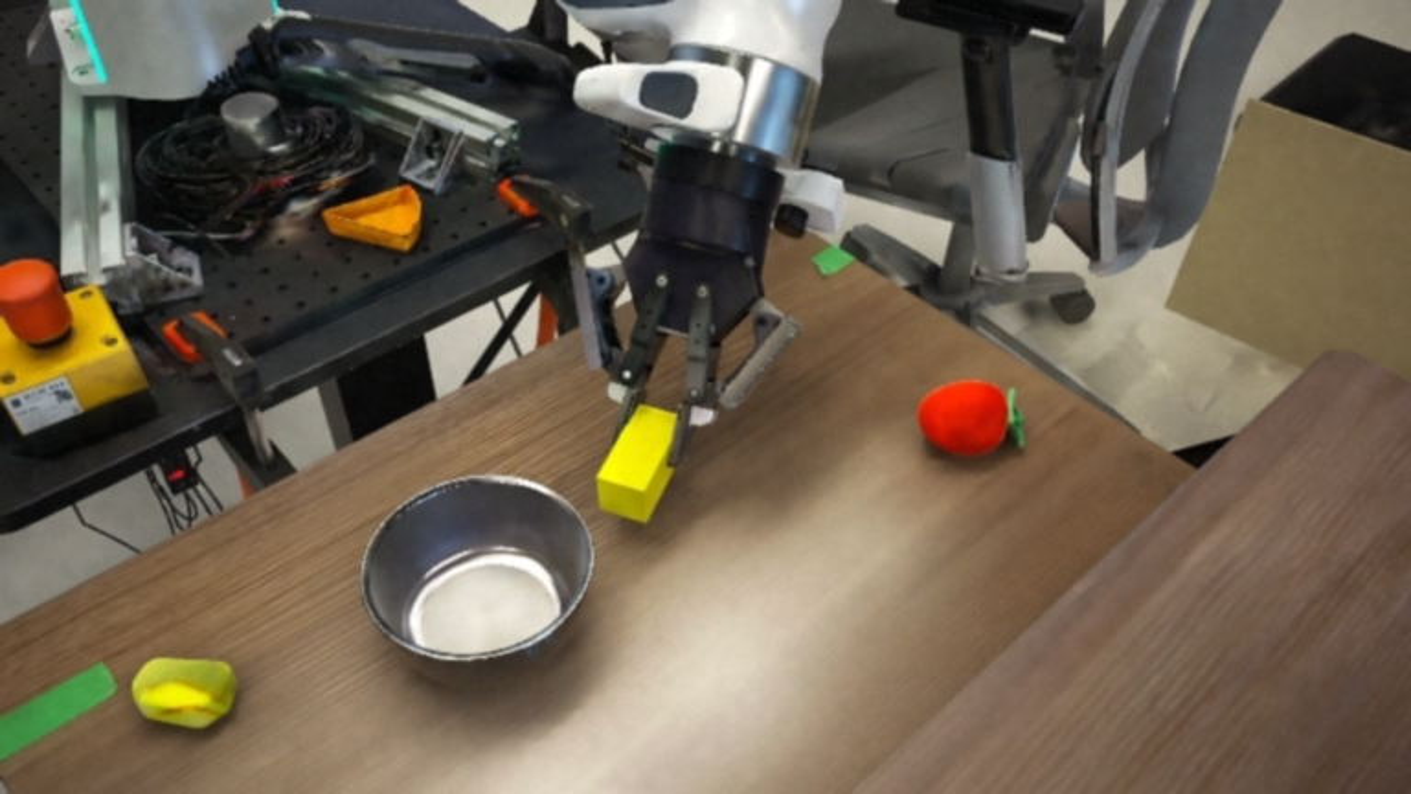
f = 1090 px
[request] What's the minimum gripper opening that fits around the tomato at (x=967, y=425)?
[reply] It measures about 4.8 cm.
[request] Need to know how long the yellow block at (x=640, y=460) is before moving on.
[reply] Maybe 6.6 cm.
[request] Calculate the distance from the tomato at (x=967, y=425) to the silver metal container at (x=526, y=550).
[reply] They're about 27.6 cm apart.
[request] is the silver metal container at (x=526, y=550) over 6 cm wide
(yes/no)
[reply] yes
